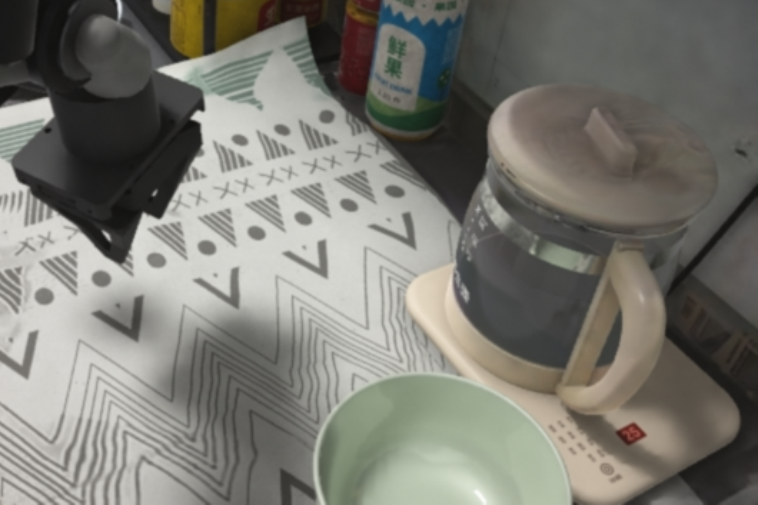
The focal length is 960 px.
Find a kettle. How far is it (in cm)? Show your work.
Location: (538, 153)
Opposite edges: (487, 133), (716, 190)
Span in the image = √((716 - 487)² + (190 - 133)²) = 236 px
True span ≈ 14.1 cm
Depth = focal length × true span / span in the image = 960 × 14.1 / 236 = 57.4 cm
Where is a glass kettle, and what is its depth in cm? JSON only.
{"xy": [515, 282], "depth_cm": 61.3}
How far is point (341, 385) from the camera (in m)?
0.675
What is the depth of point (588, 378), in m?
0.638
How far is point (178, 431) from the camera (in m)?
0.635
